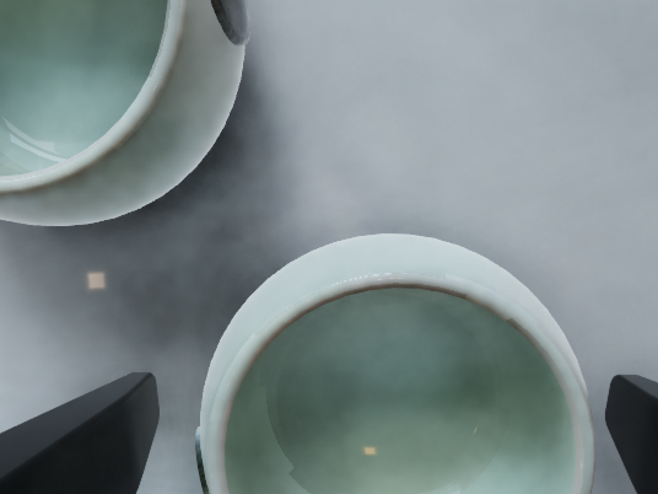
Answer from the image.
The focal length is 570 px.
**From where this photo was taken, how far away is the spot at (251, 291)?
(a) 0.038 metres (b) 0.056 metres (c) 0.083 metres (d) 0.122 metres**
d

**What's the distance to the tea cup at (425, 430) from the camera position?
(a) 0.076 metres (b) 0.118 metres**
b

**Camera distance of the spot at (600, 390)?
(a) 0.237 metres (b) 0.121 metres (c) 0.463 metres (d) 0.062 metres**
b

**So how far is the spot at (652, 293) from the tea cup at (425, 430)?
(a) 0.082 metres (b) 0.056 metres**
b

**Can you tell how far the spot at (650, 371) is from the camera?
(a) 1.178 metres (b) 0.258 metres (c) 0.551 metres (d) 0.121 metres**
d

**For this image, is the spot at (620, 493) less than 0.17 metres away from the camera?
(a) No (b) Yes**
b

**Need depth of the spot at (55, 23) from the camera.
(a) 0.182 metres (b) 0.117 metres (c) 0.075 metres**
b

